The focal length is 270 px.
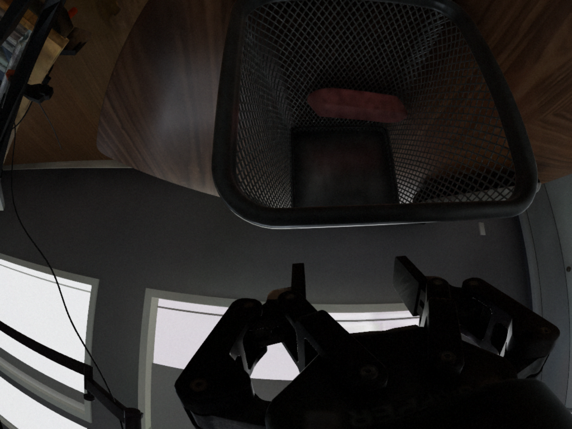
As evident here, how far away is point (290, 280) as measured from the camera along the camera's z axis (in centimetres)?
169.8

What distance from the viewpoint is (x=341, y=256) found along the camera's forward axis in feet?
5.808

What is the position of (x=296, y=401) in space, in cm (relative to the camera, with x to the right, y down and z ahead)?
(0.3, 5.2, 6.1)

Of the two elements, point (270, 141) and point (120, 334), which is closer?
point (270, 141)

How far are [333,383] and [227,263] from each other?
1.724 metres

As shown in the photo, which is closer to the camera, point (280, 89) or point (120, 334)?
point (280, 89)

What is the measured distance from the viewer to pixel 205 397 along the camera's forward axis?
61 mm

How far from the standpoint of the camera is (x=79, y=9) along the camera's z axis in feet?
2.368

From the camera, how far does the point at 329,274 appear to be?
1720 mm

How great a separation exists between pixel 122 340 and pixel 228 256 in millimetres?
991

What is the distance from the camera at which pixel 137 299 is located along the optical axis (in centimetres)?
158.8

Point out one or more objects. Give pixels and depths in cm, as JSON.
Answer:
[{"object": "pink eraser", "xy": [390, 105], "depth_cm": 13.2}, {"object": "grey mesh penholder", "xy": [335, 175], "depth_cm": 17.2}]

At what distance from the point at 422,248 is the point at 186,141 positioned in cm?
197.4

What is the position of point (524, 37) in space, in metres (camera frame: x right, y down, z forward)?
(0.130, -0.097, 0.081)

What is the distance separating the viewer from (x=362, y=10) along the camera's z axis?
0.093 metres

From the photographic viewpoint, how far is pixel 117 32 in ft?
2.965

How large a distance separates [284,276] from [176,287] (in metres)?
0.730

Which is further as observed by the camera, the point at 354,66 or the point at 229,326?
the point at 354,66
